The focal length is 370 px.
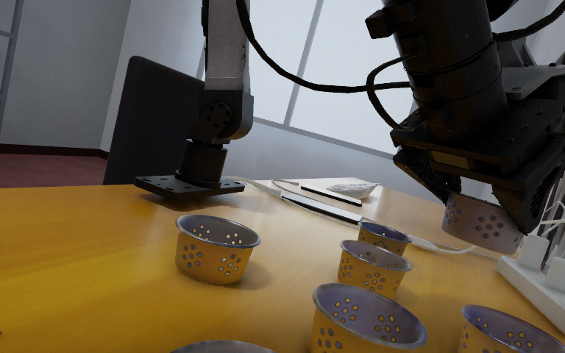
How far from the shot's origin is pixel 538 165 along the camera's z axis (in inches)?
9.26

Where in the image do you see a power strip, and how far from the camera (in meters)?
(535, 248), 0.562 meters

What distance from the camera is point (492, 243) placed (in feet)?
0.973

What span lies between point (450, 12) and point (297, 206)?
500 millimetres

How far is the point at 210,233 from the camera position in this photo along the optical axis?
351 millimetres

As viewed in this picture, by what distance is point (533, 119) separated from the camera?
24.5 cm

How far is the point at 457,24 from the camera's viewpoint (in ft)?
0.714

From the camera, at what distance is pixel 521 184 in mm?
233

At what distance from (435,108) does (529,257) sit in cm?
45.0

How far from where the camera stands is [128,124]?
1.113 m

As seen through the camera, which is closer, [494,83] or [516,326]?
[494,83]

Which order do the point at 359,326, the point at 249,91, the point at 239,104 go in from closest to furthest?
the point at 359,326 < the point at 239,104 < the point at 249,91

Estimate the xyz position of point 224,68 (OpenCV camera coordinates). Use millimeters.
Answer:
(-80, -149, 511)

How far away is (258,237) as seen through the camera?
32.7 centimetres

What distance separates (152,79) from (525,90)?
3.529 ft

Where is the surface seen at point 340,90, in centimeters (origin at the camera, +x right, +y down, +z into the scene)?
(5.3, -7.9, 34.1)

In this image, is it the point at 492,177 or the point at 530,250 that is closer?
the point at 492,177

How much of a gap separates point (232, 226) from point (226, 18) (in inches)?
12.13

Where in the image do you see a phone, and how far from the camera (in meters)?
(324, 192), 0.936 meters
